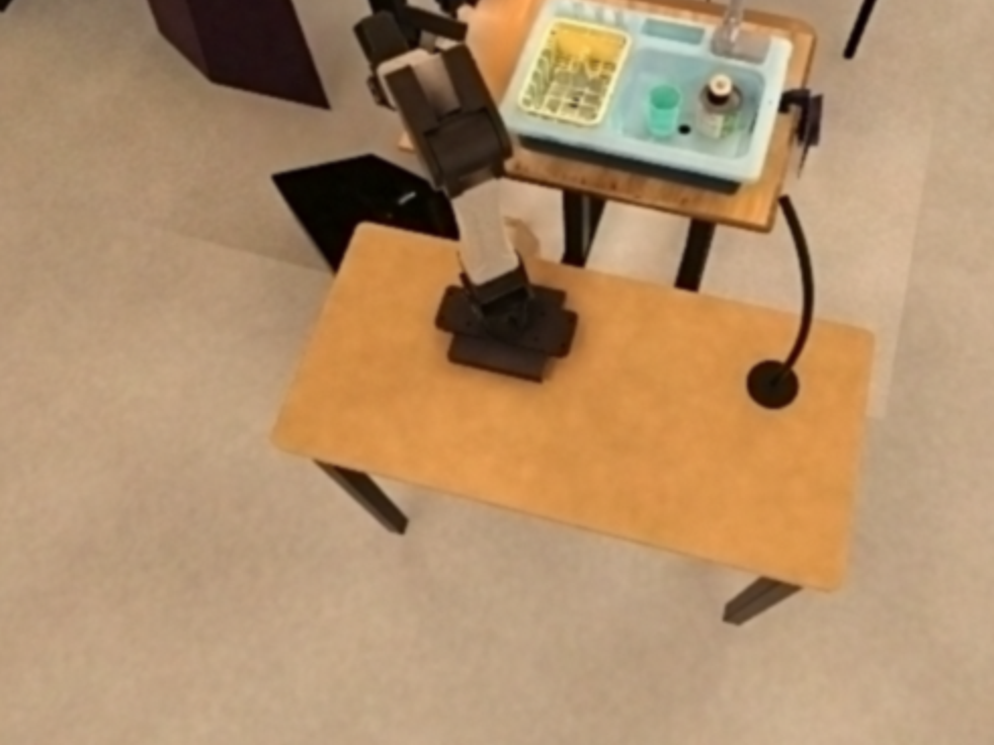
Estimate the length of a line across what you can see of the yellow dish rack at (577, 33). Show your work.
Real span ≈ 13.1 cm
Edges: (534, 57), (613, 87)
Span in the image = √((613 - 534)² + (87 - 57)²) = 85 px
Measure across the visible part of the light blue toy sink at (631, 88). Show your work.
Real span ≈ 39.9 cm
Edges: (516, 63), (775, 121)
Span in the image = √((775 - 516)² + (121 - 63)²) = 265 px
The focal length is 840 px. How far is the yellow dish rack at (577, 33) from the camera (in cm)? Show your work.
Depth = focal length × real span / span in the image = 840 × 13.1 / 85 = 129.5 cm
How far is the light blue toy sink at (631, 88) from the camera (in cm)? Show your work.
Depth = focal length × real span / span in the image = 840 × 39.9 / 265 = 126.5 cm
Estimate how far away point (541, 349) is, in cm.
119.0
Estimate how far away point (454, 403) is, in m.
1.203
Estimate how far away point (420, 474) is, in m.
1.164
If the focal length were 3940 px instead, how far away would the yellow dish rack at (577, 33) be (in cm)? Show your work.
Depth = focal length × real span / span in the image = 3940 × 13.1 / 85 = 607.2 cm
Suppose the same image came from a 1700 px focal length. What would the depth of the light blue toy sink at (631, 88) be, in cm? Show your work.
Depth = focal length × real span / span in the image = 1700 × 39.9 / 265 = 256.0 cm
